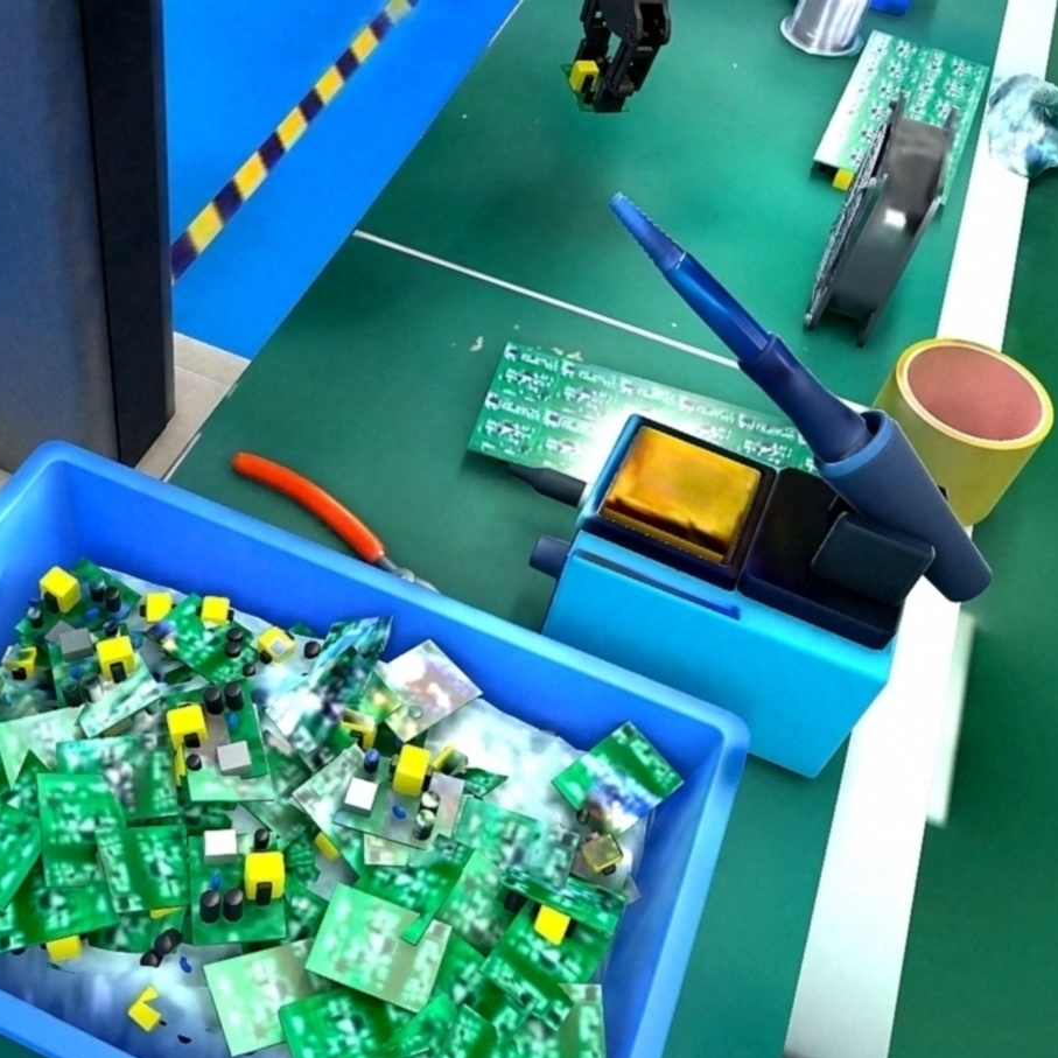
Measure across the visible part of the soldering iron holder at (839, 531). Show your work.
Physical span ≈ 17.9 cm
Edge pixels: (622, 427), (992, 576)
Span in the image = √((992 - 622)² + (576 - 427)²) = 399 px
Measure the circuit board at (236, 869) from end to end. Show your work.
Physical span ≈ 4.6 cm
Edge pixels: (235, 829), (239, 942)
Span in the image = √((239 - 235)² + (942 - 829)²) = 113 px
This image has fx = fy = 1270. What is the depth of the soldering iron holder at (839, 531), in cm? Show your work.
Distance = focal length × physical span / span in the image = 1270 × 17.9 / 399 = 57.0 cm
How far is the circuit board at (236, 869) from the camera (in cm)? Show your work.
Distance = focal length × physical span / span in the image = 1270 × 4.6 / 113 = 51.7 cm
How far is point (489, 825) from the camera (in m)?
0.52
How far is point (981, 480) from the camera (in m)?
0.71
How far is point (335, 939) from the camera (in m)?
0.48
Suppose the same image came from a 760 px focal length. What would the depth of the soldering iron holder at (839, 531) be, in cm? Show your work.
Distance = focal length × physical span / span in the image = 760 × 17.9 / 399 = 34.1 cm
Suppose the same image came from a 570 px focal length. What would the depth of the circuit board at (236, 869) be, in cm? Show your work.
Distance = focal length × physical span / span in the image = 570 × 4.6 / 113 = 23.2 cm
